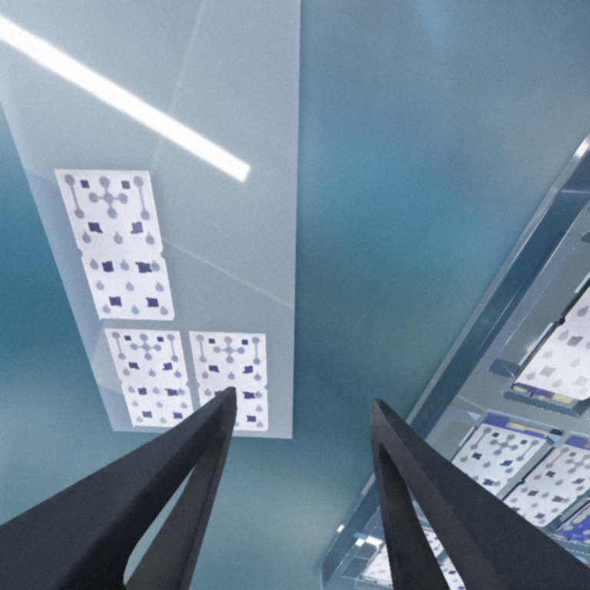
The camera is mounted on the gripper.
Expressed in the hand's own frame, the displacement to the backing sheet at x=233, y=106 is 3.2 centimeters left, 11.2 centimeters up and 4.7 centimeters forward.
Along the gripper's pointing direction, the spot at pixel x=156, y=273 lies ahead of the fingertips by 4.6 centimeters.
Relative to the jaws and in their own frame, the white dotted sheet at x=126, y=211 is 8.8 centimeters left, 7.0 centimeters up and 4.5 centimeters forward.
